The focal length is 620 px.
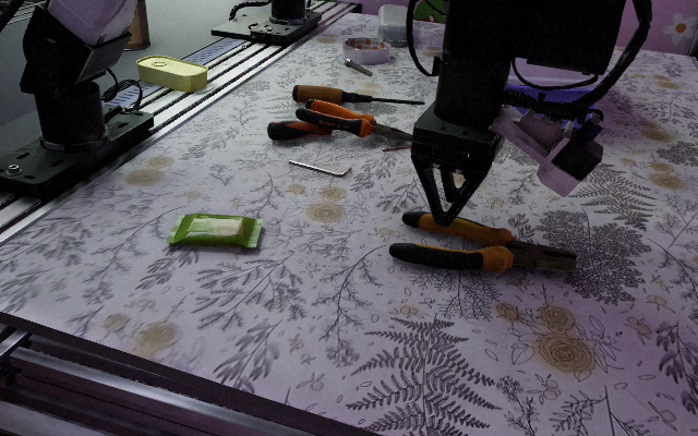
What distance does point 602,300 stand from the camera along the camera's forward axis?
1.697 ft

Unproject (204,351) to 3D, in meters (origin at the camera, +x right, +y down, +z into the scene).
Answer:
(-0.103, 0.096, 0.441)

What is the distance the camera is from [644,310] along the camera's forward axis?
50.9 centimetres

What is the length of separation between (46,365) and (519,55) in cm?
41.9

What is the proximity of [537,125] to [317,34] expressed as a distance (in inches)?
30.75

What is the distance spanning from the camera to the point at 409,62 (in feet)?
3.519

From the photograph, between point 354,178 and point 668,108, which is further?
point 668,108

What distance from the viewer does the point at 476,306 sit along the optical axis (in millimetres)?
501

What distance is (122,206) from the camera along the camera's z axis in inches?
23.75

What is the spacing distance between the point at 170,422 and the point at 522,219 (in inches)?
15.23

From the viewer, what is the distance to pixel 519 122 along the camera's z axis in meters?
0.512

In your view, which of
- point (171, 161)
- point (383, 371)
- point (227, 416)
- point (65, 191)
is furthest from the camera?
point (171, 161)

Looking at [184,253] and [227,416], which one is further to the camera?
[184,253]

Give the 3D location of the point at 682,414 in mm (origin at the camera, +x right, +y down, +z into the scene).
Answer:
(224, 132, 415)

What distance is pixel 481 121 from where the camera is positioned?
50.6 cm

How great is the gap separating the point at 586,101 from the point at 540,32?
8.1 centimetres

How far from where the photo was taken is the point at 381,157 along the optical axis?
28.92 inches
